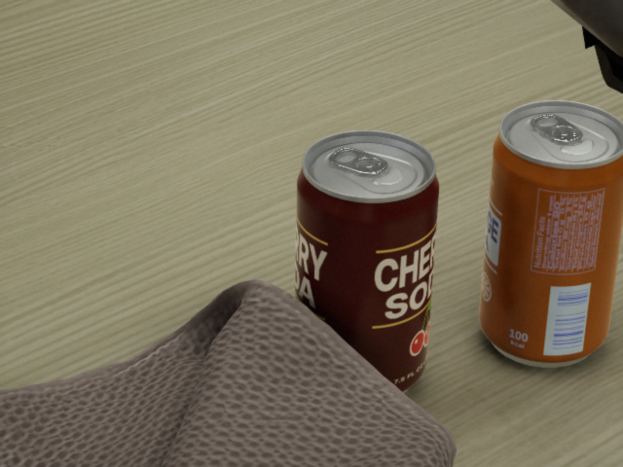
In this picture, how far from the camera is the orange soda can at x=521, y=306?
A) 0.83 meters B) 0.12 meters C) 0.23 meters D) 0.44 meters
A) 0.83 meters
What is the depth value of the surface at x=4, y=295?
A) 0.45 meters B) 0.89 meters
B) 0.89 meters
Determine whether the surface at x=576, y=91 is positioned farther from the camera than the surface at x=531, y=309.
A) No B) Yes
B) Yes
